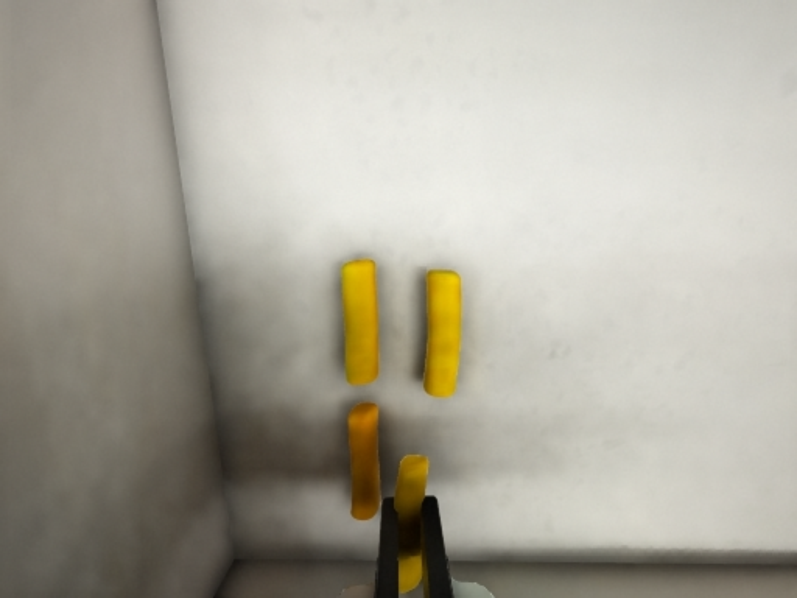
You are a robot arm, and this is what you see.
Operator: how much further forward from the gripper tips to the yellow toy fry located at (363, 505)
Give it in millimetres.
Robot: About 11 mm.
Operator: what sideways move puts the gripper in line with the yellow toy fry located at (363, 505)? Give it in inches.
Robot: Left 0.8 in.
